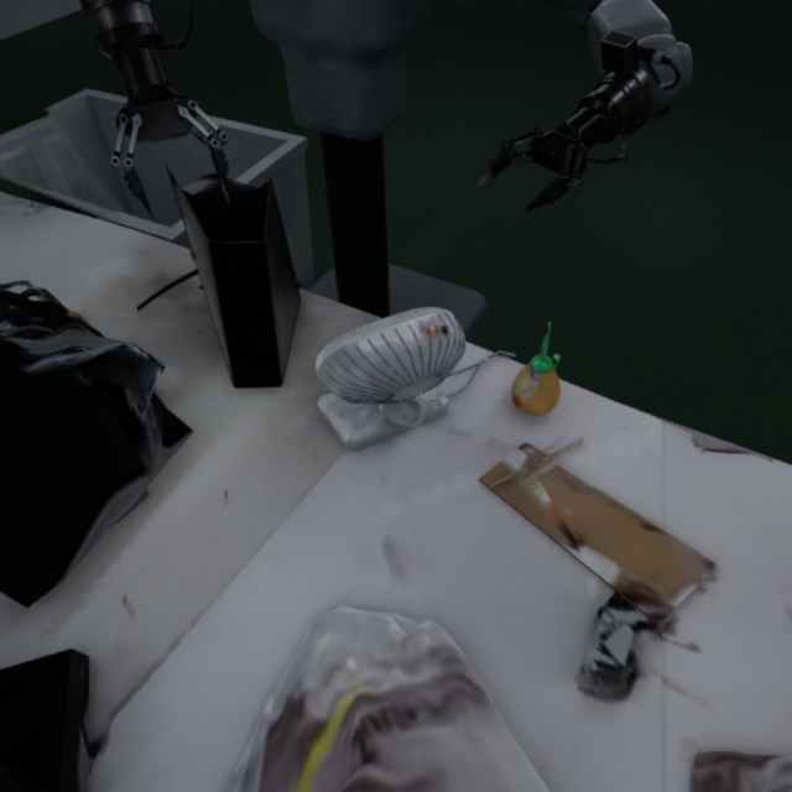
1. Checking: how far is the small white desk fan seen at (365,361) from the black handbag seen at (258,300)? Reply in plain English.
From the small white desk fan seen at (365,361) to the black handbag seen at (258,300) it is 19.4 cm.
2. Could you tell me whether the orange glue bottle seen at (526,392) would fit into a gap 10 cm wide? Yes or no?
Yes.
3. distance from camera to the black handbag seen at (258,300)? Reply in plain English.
The black handbag seen at (258,300) appears at a camera distance of 74.5 cm.
